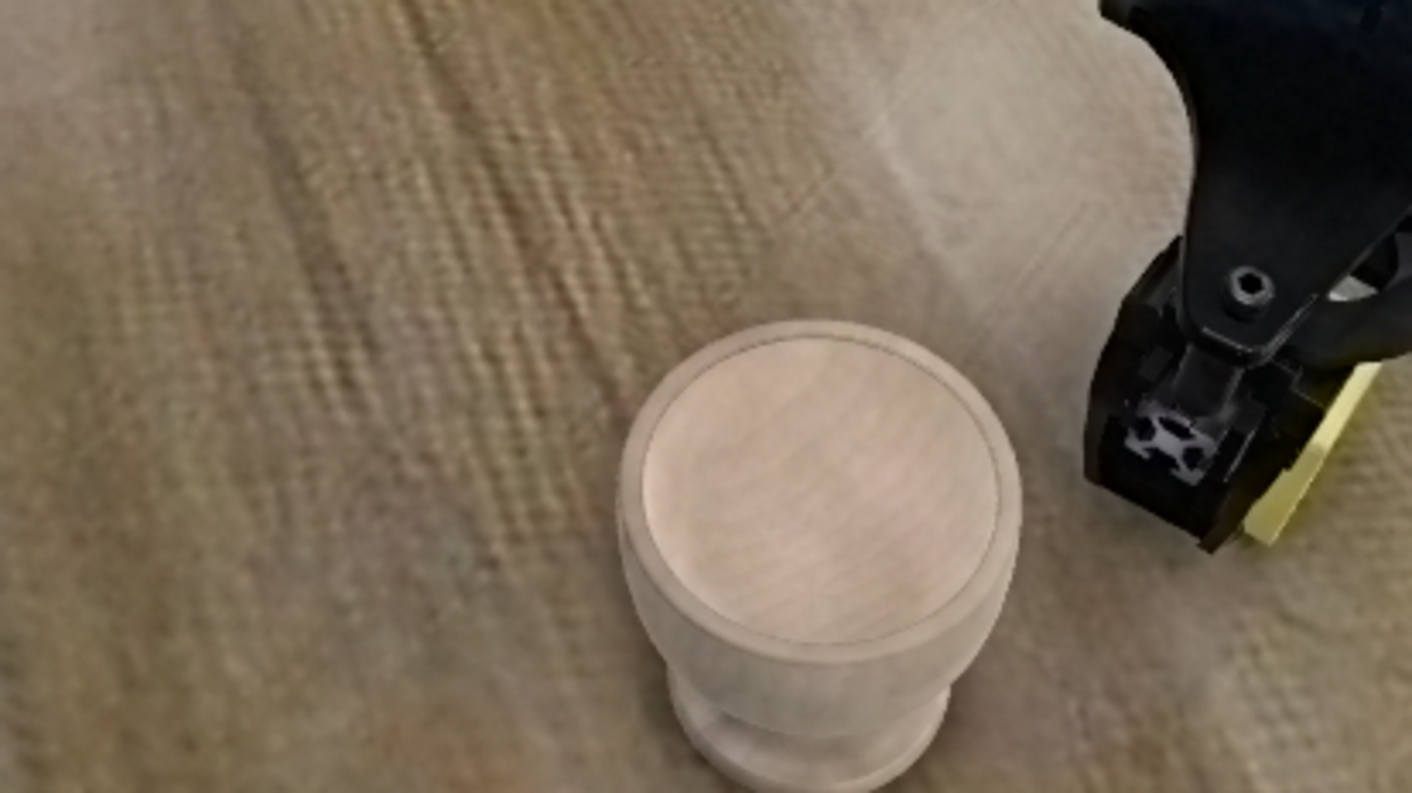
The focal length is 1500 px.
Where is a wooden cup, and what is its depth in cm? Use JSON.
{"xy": [839, 541], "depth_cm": 20.7}
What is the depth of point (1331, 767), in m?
0.225
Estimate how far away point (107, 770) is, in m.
0.215
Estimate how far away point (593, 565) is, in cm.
23.5
